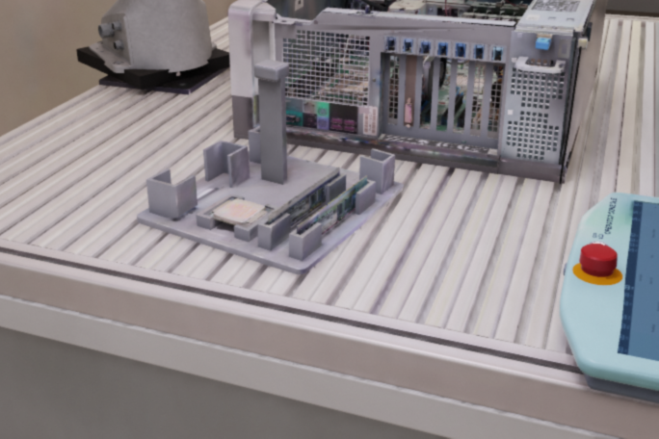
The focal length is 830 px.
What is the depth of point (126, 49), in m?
1.275
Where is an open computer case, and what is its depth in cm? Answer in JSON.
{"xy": [517, 13], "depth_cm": 125.7}
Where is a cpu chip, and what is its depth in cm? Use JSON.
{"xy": [249, 214], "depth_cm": 83.7}
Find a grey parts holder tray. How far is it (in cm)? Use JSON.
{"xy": [245, 172], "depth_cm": 94.2}
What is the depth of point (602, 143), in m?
1.070
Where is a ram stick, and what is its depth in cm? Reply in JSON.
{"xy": [347, 199], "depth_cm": 84.8}
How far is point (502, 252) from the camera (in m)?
0.799
